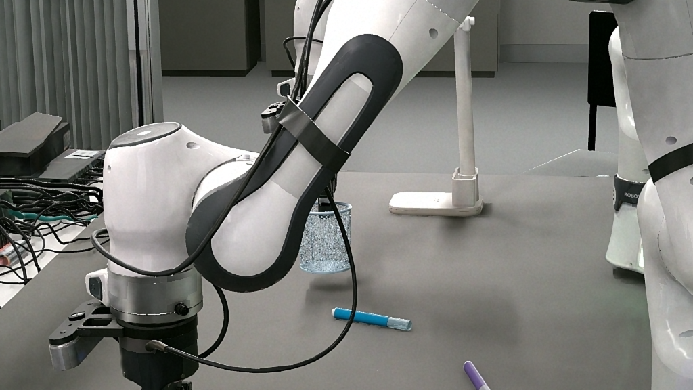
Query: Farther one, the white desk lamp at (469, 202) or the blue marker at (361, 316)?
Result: The white desk lamp
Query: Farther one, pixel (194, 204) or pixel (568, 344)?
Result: Pixel (568, 344)
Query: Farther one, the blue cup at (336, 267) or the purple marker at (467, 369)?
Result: The blue cup
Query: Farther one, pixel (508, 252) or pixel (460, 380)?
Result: Pixel (508, 252)
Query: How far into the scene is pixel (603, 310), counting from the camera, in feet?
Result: 8.2 ft
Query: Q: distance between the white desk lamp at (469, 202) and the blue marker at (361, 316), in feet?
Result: 2.1 ft
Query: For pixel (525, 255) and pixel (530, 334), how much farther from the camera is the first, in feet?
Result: 1.3 ft
